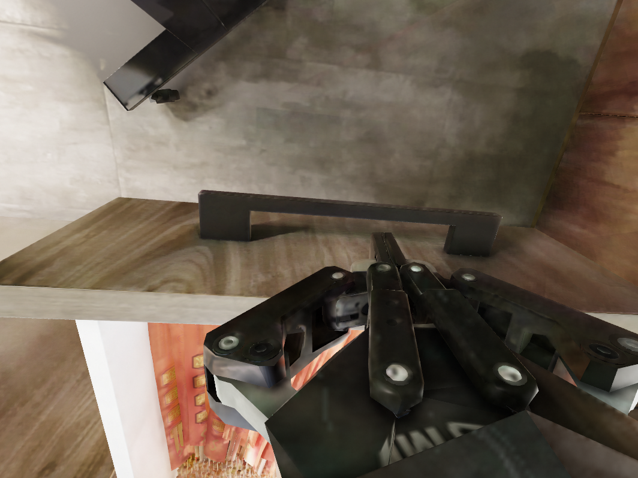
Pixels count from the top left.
- the orange-red packet @ [177, 359] above/below tool axis (wrist cam) (centimetres; count down as positive): 15
- point [120, 345] above/below tool axis (wrist cam) (centimetres; use signs: + is down): 8
- point [143, 335] above/below tool axis (wrist cam) (centimetres; count down as positive): 10
- the orange-red packet @ [177, 359] left/right of gripper: left
